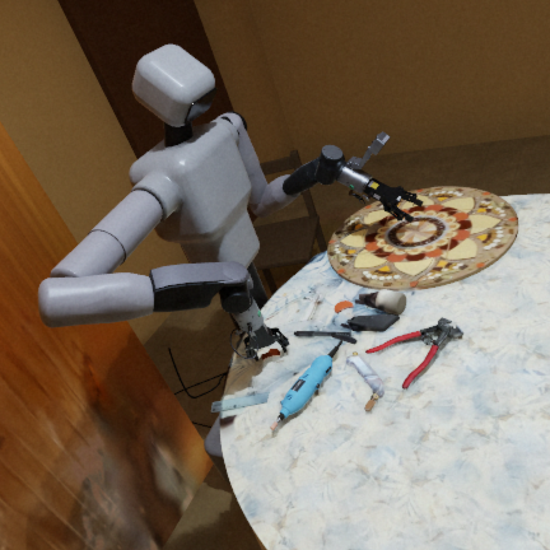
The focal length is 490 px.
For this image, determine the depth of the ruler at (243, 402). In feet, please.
3.6 feet

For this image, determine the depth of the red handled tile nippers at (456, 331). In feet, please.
3.4 feet

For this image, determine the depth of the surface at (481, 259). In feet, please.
4.0 feet

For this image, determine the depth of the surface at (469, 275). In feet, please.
3.9 feet

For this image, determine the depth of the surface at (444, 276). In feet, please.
4.0 feet

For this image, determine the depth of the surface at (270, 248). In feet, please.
7.6 feet

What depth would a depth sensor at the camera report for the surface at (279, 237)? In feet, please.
7.8 feet

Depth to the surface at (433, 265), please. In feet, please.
4.2 feet

